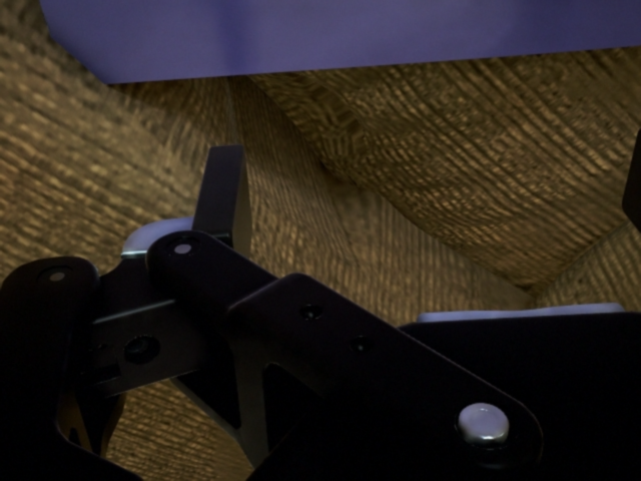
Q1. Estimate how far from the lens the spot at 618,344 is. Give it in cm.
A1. Approximately 9.3cm

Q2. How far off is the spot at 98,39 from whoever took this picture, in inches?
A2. Approximately 6.2in

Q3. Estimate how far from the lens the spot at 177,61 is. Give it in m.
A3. Approximately 0.163m

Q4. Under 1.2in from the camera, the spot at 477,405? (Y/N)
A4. N

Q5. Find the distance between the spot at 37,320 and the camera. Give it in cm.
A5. Approximately 9.7cm

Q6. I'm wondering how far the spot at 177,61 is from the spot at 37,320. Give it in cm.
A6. Approximately 8.4cm

